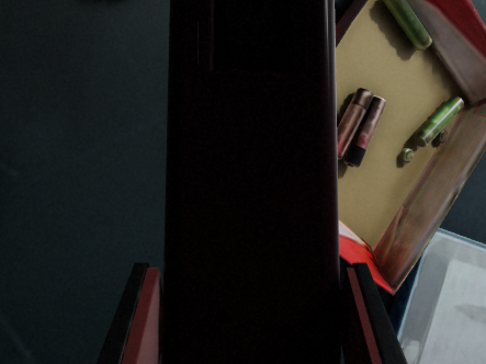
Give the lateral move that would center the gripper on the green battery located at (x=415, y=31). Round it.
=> 10 centimeters to the right
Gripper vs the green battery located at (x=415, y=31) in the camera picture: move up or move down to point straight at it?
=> Up
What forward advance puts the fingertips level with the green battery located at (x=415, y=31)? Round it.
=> 18 centimeters
